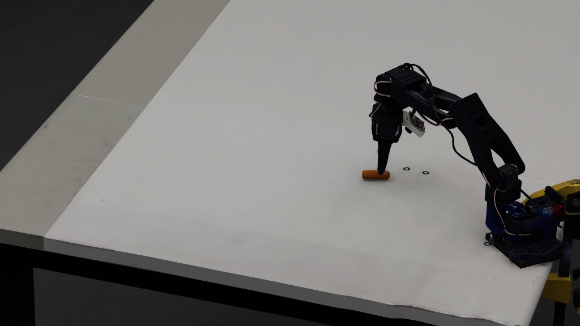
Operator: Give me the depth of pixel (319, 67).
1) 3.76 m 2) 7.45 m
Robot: 1
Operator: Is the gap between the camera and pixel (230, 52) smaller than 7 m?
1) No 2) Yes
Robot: 2
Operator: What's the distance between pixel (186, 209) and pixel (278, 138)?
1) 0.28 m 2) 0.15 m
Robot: 1
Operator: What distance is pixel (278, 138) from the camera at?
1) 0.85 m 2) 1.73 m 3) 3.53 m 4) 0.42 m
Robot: 3
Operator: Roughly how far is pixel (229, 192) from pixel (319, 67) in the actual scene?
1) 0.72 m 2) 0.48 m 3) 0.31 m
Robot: 2
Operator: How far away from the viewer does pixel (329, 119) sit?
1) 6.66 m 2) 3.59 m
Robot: 2
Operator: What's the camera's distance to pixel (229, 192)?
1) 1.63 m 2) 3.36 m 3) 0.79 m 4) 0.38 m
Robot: 2
